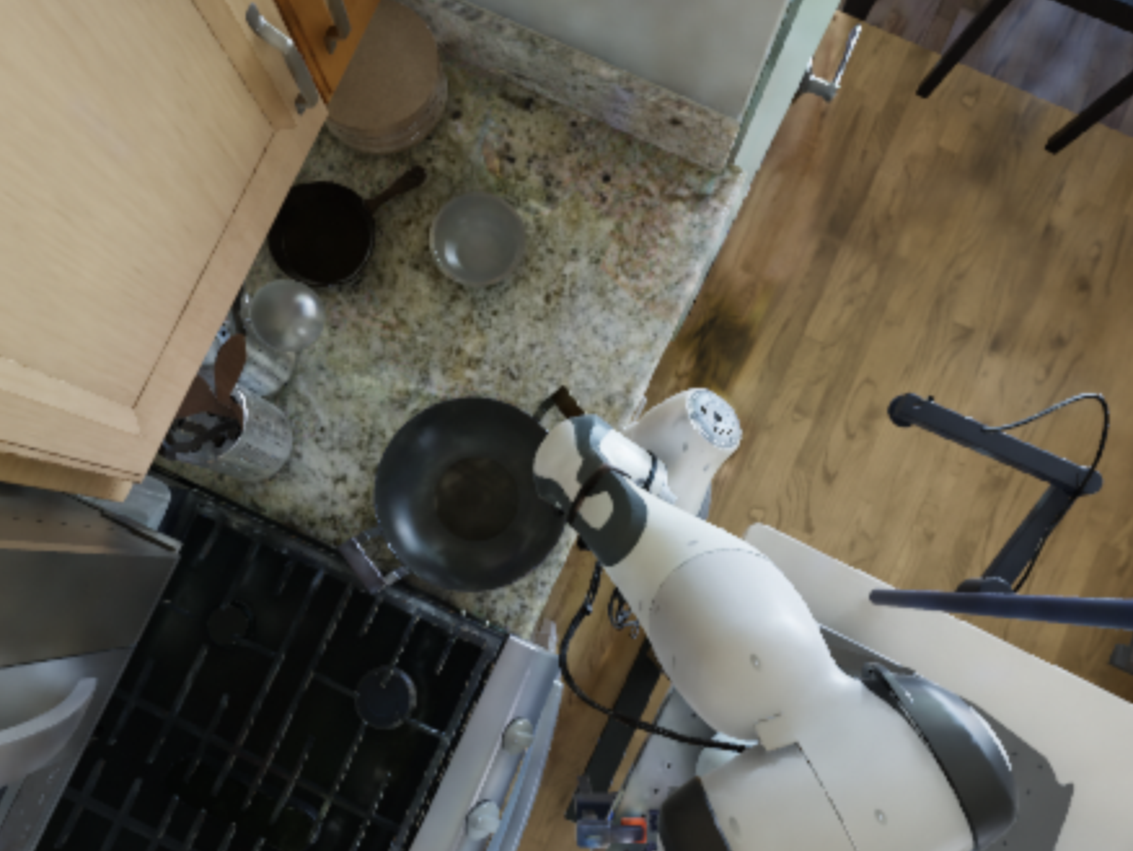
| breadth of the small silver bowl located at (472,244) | 13.6 centimeters. |
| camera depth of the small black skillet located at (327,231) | 117.5 centimeters. |
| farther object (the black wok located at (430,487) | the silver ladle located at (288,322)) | The black wok. |
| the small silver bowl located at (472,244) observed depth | 117.5 centimeters. |
